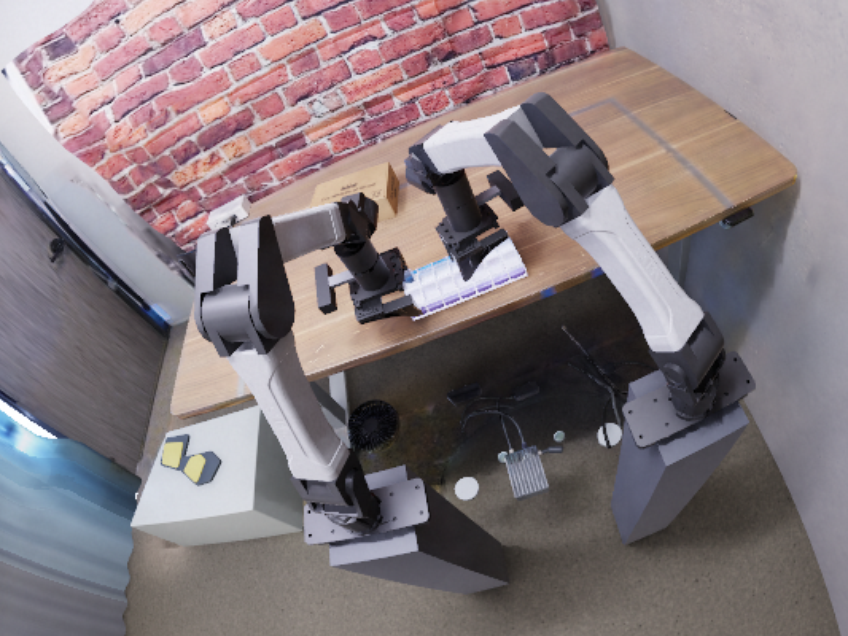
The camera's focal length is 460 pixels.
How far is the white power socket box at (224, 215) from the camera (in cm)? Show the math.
True size ~ 15.7 cm
Edge pixels: (206, 225), (250, 203)
Apparent size = sqrt((250 - 206)**2 + (225 - 203)**2) = 49 px
Depth = focal length * true size / apparent size = 460 * 15.7 / 49 = 147.4 cm
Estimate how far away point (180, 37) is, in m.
1.066
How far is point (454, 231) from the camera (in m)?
0.771
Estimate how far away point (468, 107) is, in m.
1.276
